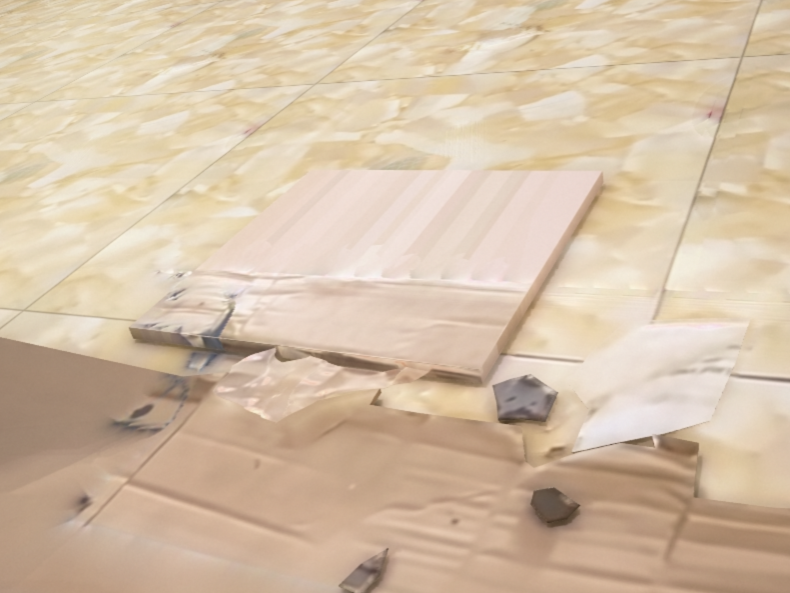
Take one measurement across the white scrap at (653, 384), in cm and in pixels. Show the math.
Real size ≈ 8.1 cm
Opposite edges: (572, 388), (726, 381)
Size in the image = √((726 − 572)² + (388 − 381)²) = 154 px
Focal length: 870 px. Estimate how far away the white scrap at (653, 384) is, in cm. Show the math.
Distance from the camera = focal length × real size / size in the image = 870 × 8.1 / 154 = 45.8 cm
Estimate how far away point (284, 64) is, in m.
1.187
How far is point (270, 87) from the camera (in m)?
1.108
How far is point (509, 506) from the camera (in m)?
0.415
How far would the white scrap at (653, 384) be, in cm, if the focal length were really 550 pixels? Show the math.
Distance from the camera = focal length × real size / size in the image = 550 × 8.1 / 154 = 28.9 cm
